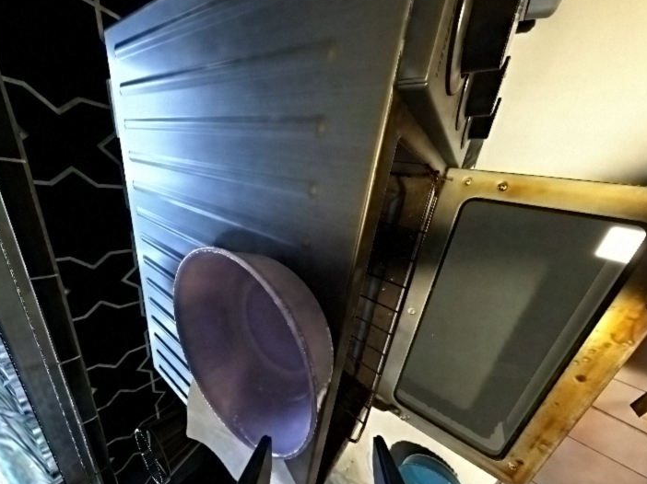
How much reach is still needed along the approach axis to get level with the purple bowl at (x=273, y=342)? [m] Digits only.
0.079
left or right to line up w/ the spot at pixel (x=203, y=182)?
left
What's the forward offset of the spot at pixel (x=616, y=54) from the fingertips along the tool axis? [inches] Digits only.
6.1
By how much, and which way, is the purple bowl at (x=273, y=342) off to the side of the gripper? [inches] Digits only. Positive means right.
-1.4
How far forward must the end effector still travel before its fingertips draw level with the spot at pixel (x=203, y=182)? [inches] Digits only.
4.2
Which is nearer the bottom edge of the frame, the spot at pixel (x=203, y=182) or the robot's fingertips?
the robot's fingertips
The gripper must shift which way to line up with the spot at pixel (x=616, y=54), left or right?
right
